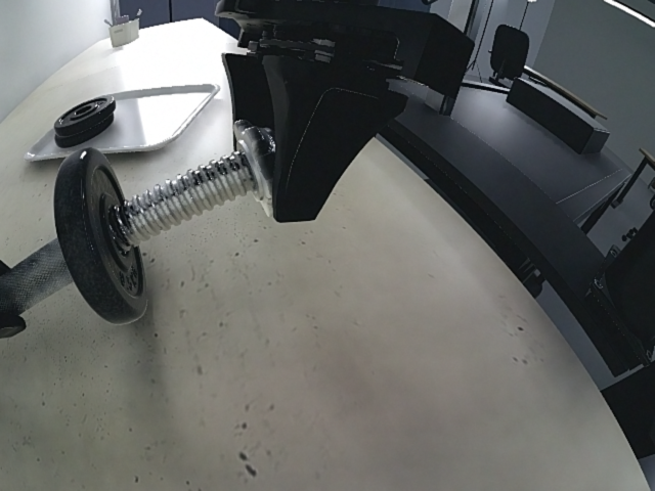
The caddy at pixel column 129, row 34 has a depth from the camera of 786 millimetres.
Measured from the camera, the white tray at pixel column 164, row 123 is 288 millimetres away.
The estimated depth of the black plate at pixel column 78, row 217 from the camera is 80 millimetres.
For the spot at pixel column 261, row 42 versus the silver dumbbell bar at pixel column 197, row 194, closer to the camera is the spot at pixel column 261, row 42.
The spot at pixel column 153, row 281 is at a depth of 160 millimetres.
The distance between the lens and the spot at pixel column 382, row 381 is 139 millimetres.
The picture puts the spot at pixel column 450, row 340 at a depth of 158 millimetres.
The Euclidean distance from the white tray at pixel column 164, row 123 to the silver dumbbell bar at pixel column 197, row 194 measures 240 millimetres.
